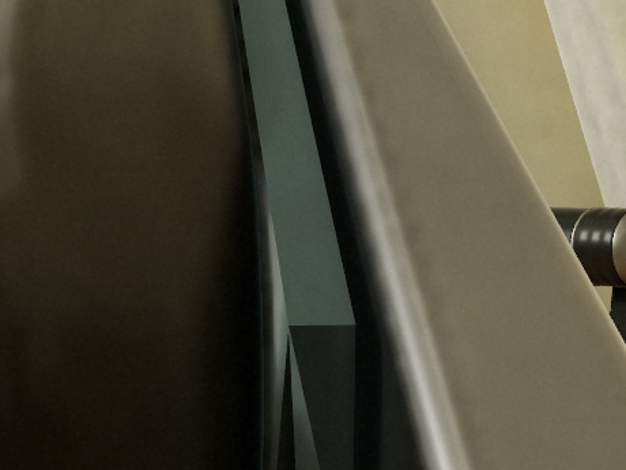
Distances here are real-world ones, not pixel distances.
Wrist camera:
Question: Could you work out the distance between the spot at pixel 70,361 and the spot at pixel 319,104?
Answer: 0.6 inches

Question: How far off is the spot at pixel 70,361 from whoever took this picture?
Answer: 1.7 inches

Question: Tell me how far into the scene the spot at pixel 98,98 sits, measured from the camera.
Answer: 1.8 inches

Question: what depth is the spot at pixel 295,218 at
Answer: 1.7 inches

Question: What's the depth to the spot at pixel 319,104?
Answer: 2.0 inches

